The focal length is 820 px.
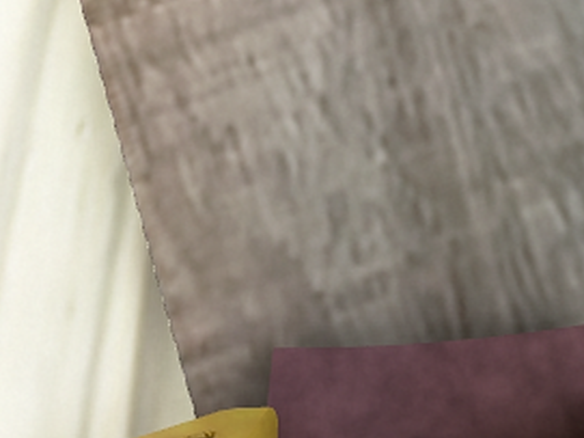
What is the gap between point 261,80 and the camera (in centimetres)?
11.5

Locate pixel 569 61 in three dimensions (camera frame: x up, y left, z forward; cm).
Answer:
(2.1, -3.7, 10.5)

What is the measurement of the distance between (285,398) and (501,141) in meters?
0.042

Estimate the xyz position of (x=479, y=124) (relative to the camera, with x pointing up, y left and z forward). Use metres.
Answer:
(0.013, -0.024, 0.106)

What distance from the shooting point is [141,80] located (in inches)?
4.71

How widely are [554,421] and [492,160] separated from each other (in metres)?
0.034

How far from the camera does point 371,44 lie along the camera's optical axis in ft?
0.369

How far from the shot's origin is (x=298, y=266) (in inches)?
4.26

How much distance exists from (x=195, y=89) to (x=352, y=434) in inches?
2.05

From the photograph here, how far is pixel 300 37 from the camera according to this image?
115mm

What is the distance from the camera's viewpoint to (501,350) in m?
0.094

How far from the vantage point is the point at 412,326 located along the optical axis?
0.103m

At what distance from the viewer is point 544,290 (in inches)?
3.91

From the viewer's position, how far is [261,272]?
109 millimetres

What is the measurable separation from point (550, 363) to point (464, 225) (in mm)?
21

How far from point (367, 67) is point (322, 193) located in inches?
0.72

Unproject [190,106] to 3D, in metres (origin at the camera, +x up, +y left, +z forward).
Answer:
(0.015, 0.013, 0.117)

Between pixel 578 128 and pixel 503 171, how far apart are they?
11mm
